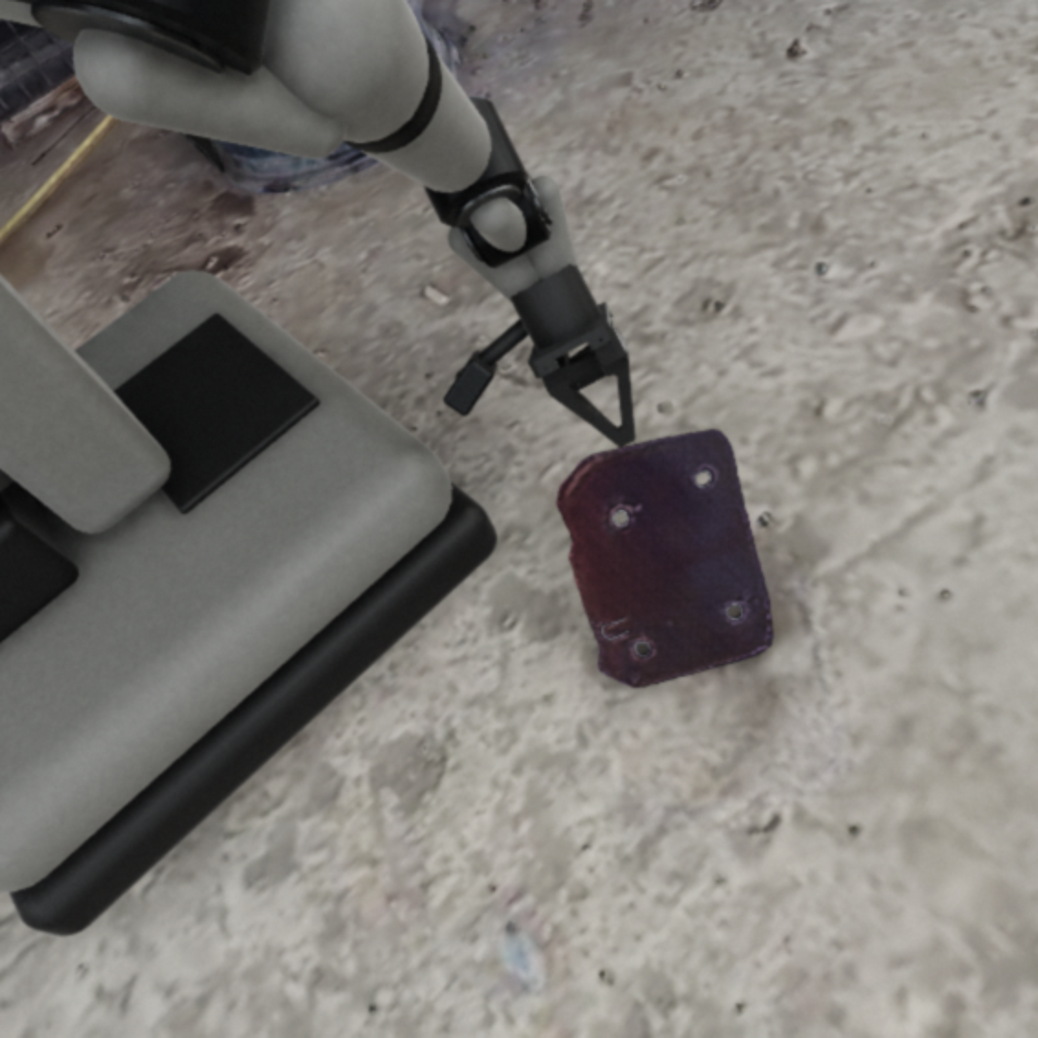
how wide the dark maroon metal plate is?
~0.15 m

